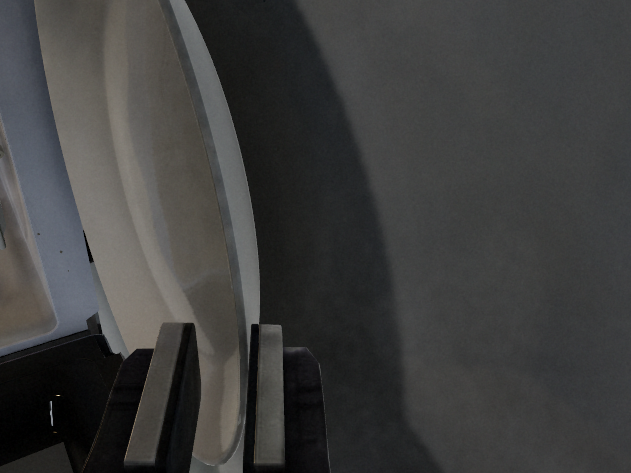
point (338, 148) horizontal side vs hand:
right
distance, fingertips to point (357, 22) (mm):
70
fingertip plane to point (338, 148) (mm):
8
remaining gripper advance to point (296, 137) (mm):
21
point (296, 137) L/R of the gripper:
right
